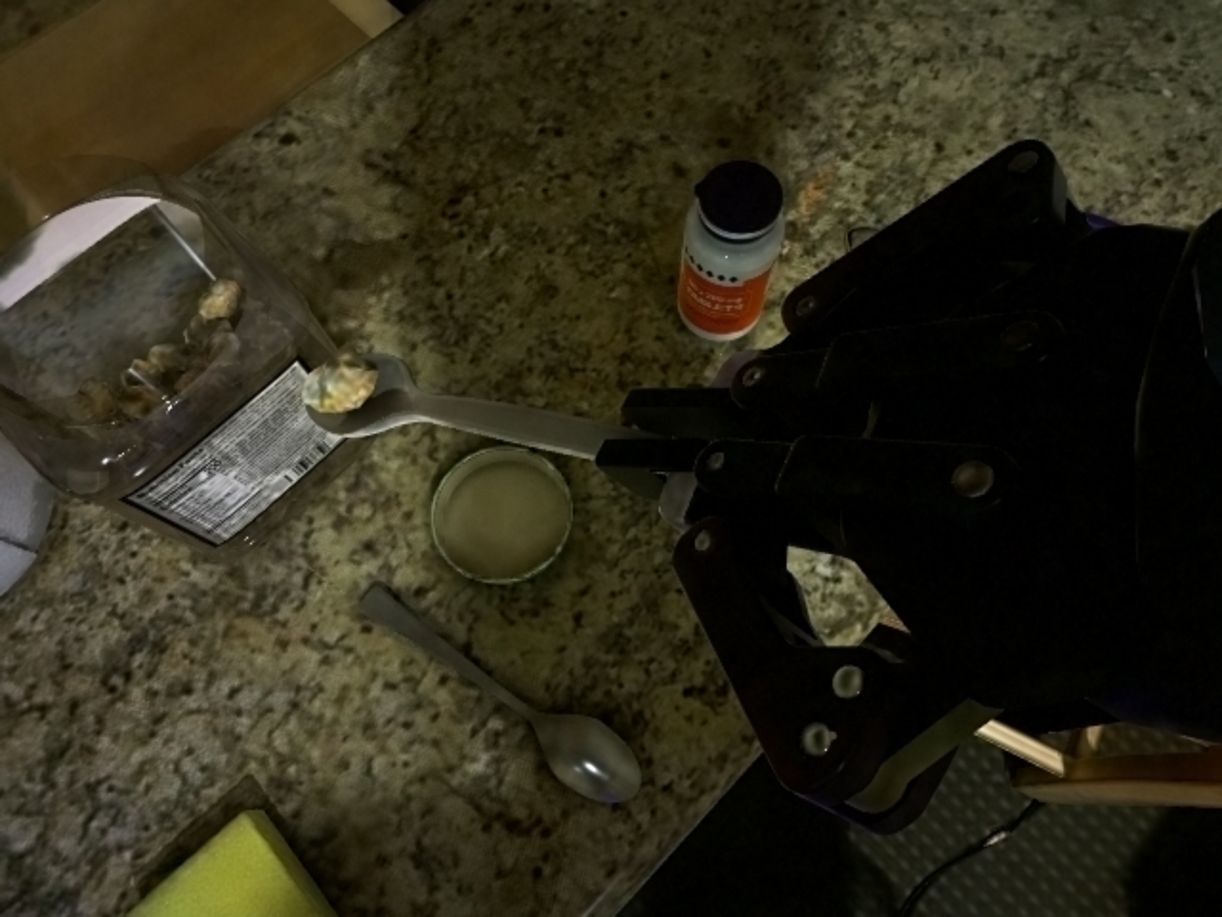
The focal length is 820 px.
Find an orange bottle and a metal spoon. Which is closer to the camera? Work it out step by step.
Orange bottle: at (722, 314), depth ≈ 45.1 cm
Metal spoon: at (596, 759), depth ≈ 39.3 cm
Compare the depths: 39.3 < 45.1
Closer: metal spoon
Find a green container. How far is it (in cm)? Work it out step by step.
Position in the image: (506, 530)
Edges: (469, 578), (532, 452)
Apparent size = √((532 − 469)² + (578 − 452)²) = 141 px
True size ≈ 7.5 cm
Depth = focal length × true size / apparent size = 820 × 7.5 / 141 = 43.6 cm
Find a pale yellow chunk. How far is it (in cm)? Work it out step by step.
Position in the image: (338, 375)
Edges: (315, 409), (364, 360)
Apparent size = √((364 − 315)² + (409 − 360)²) = 69 px
True size ≈ 2.5 cm
Depth = focal length × true size / apparent size = 820 × 2.5 / 69 = 29.7 cm
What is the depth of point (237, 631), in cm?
43.2
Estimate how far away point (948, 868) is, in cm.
124.8
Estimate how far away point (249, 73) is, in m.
0.679
